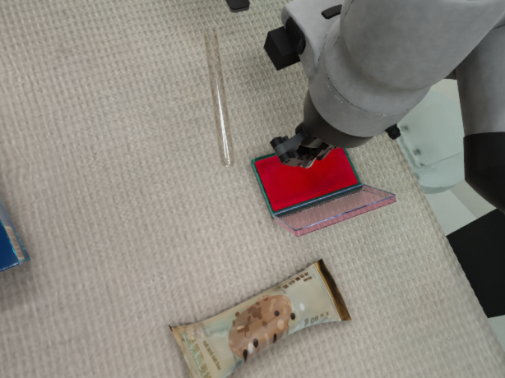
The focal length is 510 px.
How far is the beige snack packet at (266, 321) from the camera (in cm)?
55.2
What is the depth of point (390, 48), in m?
0.299
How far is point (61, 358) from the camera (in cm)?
51.3
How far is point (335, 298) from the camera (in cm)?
57.8
